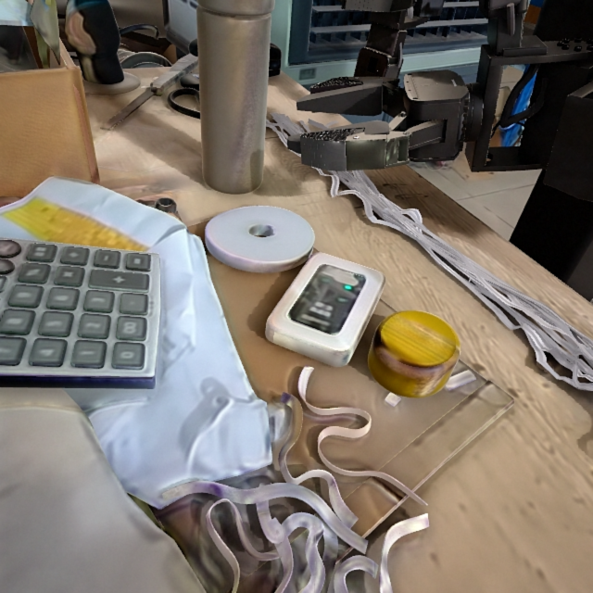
Question: Where along the depth axis is the white rounded rectangular box at 331,292, counting from the camera (centimeters)?
Answer: 34.9 centimetres

Question: For this image, determine the depth of the short yellow cylinder at 415,364. [centimeters]
Answer: 29.1 centimetres

Question: How long would a straight line from the white rounded rectangular box at 331,292 to the short yellow cylinder at 415,364 be (centimeters)?
Answer: 8.6 centimetres

Question: Tell me the distance from the viewpoint to the spot at 545,201. [centimeters]
Answer: 91.6 centimetres

Question: What's the depth to the steel flask at 245,99 (centimeters)?
Answer: 41.7 centimetres

Question: What's the camera depth reading for the spot at 6,331 (centimeters)?
Answer: 27.1 centimetres

Question: What's the distance from my viewpoint to the spot at 17,321 (centimeters)?
Answer: 27.8 centimetres

